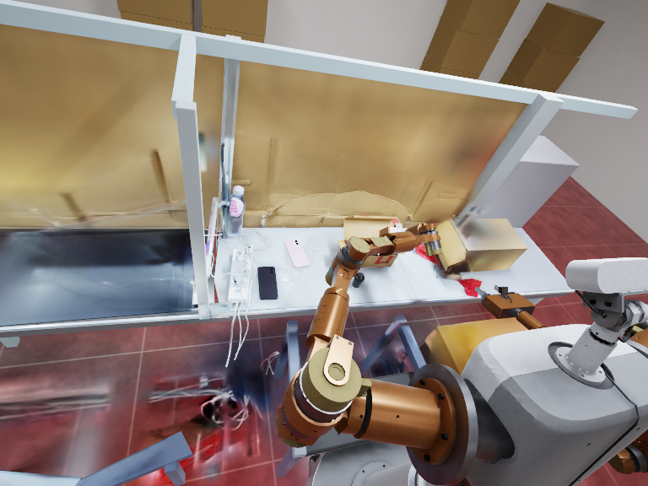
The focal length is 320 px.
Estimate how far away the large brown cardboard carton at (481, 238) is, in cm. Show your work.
Real span: about 24.2 cm
Edges: (481, 218), (481, 270)
Span in the image = 270 - 218 = 52 px
Distance = focal length * real span / span in the image = 320 * 24.2 / 52 = 148.9 cm
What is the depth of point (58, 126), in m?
0.90
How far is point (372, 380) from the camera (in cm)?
47.9
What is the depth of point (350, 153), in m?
1.23
